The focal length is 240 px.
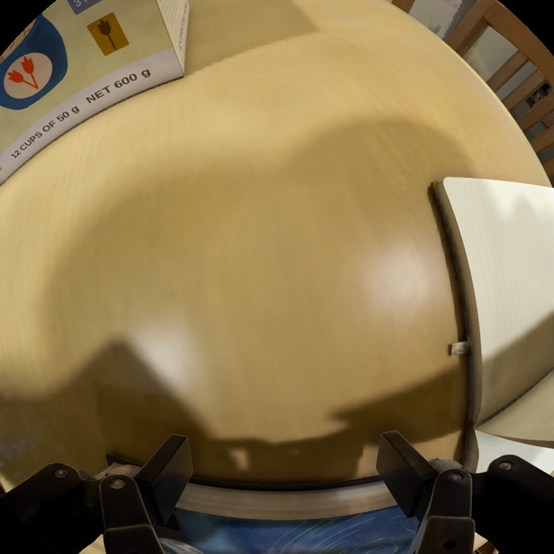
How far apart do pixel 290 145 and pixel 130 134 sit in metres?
0.109

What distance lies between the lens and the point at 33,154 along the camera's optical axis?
0.126 meters

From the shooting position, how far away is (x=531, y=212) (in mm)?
102

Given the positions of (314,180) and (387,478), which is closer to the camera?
(387,478)

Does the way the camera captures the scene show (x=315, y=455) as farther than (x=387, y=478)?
Yes

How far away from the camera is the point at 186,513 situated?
6.5 centimetres

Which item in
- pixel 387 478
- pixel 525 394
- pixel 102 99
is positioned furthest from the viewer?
pixel 102 99

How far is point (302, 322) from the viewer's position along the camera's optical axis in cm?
10.6

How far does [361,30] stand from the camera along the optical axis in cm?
14.3

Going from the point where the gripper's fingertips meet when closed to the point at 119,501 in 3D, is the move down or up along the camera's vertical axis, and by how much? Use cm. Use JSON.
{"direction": "up", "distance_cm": 2.2}

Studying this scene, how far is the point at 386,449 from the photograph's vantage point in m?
0.075

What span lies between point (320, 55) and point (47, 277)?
25.5 centimetres

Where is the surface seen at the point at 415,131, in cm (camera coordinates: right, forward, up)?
(9.0, 12.1, 9.5)

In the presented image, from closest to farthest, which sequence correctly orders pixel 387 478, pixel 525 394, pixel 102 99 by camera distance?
1. pixel 387 478
2. pixel 525 394
3. pixel 102 99

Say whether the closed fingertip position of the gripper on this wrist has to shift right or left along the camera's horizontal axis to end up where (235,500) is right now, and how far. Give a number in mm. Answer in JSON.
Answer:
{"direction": "left", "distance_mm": 24}

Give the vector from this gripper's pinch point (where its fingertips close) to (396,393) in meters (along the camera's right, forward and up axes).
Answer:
(0.055, 0.007, 0.021)

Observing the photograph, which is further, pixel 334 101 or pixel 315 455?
pixel 334 101

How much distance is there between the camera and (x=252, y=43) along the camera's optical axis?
0.137 meters

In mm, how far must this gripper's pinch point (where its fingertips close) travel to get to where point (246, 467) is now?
26

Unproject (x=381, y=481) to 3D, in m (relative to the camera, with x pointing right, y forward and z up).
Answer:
(0.056, 0.089, -0.109)

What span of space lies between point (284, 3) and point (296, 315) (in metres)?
0.339

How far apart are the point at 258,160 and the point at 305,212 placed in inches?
1.52

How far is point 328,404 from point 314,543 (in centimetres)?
7.3

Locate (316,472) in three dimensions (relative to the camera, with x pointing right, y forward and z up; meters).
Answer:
(0.020, 0.095, -0.099)

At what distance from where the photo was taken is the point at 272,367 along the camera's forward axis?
103 mm

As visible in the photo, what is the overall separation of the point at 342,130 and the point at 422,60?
0.158 m

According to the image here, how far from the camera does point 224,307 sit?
0.107 metres
